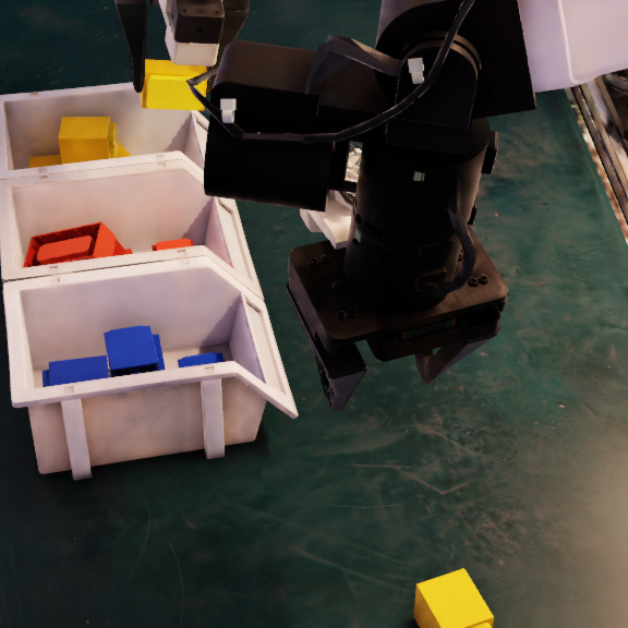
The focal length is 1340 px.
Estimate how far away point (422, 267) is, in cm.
65.7
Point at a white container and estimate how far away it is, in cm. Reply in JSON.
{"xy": [62, 327], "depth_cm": 93.6}
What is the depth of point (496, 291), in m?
0.701
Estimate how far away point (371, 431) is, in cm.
92.6
